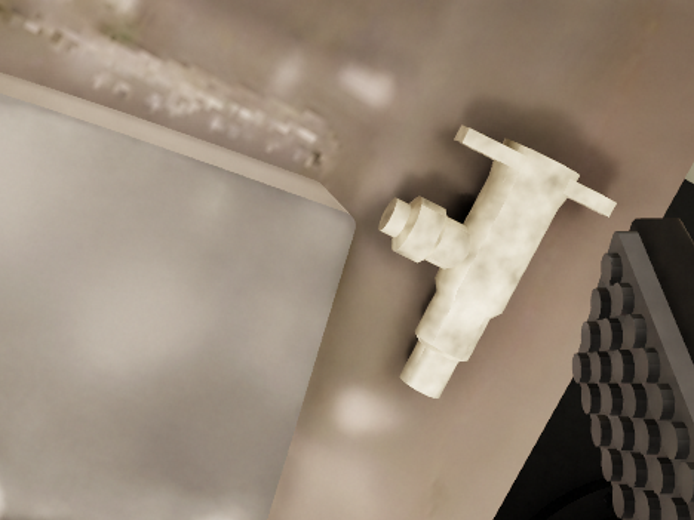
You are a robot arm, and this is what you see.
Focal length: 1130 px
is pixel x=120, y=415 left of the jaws yes
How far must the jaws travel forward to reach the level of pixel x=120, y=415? 1.0 in
